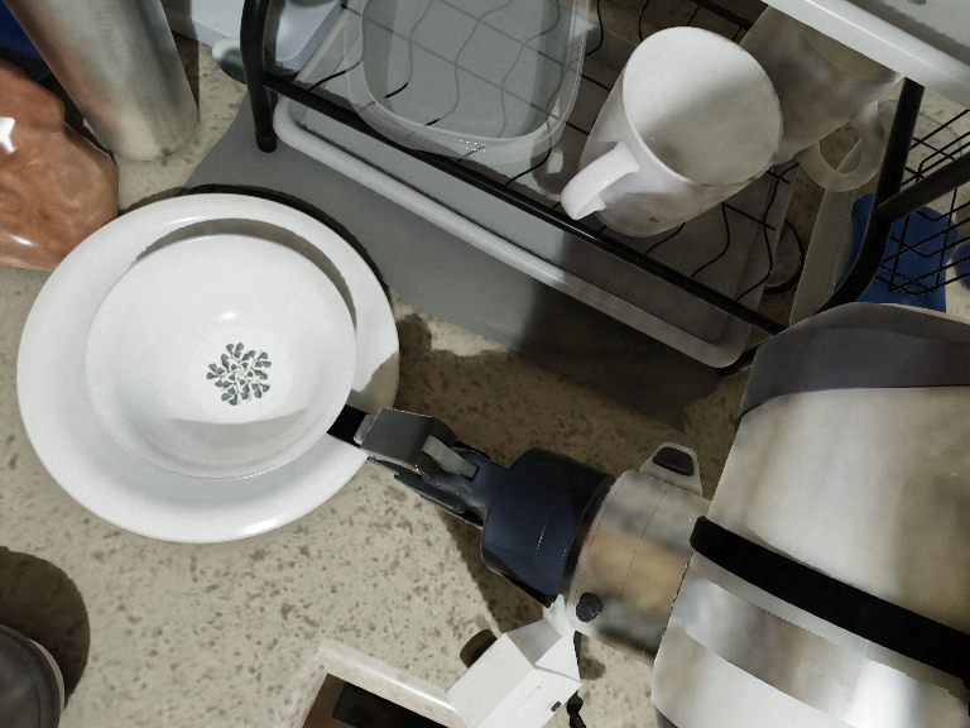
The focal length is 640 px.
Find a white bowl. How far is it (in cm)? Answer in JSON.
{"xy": [201, 357], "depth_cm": 43.2}
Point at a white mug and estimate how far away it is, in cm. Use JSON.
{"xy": [642, 169], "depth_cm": 37.8}
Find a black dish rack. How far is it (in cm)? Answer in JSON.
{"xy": [257, 71], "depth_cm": 40.9}
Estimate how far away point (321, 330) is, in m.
0.42
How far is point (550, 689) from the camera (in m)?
0.32
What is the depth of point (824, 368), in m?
0.20
